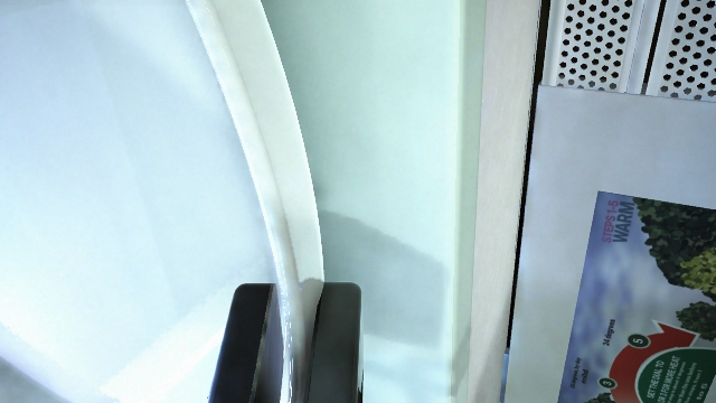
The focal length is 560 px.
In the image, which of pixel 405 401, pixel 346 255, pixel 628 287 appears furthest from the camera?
pixel 628 287

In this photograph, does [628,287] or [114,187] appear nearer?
[114,187]

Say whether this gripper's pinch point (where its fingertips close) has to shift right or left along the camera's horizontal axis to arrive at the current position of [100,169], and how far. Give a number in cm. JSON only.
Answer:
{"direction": "left", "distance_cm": 4.1}

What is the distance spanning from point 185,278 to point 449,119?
65mm

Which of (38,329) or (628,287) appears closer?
(38,329)

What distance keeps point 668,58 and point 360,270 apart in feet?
0.588

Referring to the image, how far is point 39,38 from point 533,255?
0.269m

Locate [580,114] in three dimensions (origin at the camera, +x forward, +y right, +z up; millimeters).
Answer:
(257, 102, 40)

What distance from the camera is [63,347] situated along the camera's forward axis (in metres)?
0.180

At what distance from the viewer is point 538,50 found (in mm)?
256

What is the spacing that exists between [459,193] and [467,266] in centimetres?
2.6

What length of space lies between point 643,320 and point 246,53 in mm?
303

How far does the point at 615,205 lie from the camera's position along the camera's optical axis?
27.4 centimetres

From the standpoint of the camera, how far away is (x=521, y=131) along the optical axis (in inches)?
10.24

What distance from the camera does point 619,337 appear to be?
0.317 m

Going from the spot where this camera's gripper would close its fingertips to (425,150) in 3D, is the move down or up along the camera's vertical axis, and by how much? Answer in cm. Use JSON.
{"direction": "up", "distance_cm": 3.1}

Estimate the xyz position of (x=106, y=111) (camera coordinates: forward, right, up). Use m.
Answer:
(0.102, -0.046, 0.016)

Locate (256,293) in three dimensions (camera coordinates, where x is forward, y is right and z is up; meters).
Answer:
(0.091, -0.016, -0.015)

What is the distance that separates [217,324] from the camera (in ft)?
0.401

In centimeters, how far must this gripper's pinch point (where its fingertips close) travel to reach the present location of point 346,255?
2.9

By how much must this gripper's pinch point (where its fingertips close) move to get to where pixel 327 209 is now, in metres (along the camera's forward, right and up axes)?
(0.020, 0.004, 0.020)

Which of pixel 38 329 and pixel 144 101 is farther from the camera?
pixel 38 329

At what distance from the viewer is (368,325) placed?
0.451ft

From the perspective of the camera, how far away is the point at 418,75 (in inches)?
3.72

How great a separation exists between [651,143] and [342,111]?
0.198m

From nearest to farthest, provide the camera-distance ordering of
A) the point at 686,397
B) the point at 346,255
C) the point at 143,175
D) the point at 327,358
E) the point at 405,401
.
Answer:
the point at 327,358, the point at 143,175, the point at 346,255, the point at 405,401, the point at 686,397

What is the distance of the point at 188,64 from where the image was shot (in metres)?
0.085
